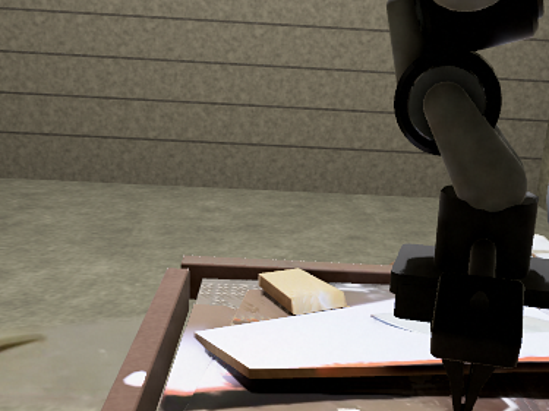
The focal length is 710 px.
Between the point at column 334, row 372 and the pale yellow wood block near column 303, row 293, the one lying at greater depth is the pale yellow wood block near column 303, row 293.
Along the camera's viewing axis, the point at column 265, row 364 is 57 centimeters out.
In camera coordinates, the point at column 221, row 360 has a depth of 61 centimeters.
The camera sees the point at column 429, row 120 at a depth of 38 centimeters.
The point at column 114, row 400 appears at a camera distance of 52 centimeters.
